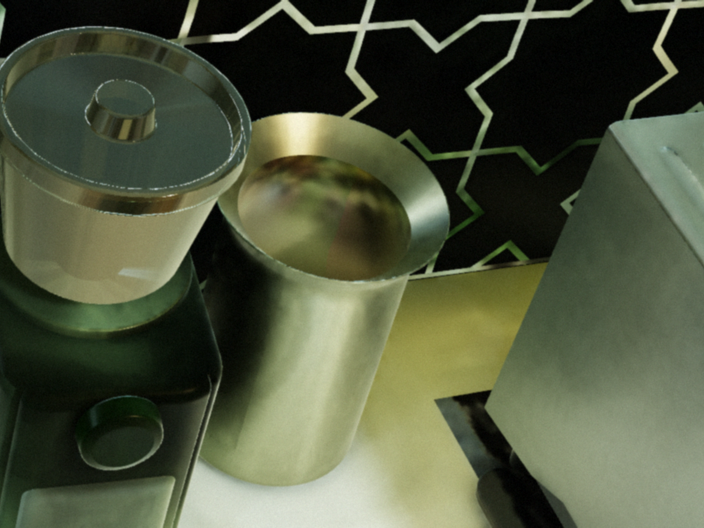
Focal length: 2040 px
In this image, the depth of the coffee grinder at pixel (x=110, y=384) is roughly 38.2in.
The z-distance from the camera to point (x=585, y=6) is 47.4in.
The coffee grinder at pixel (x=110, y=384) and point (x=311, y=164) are 8.7in apart.
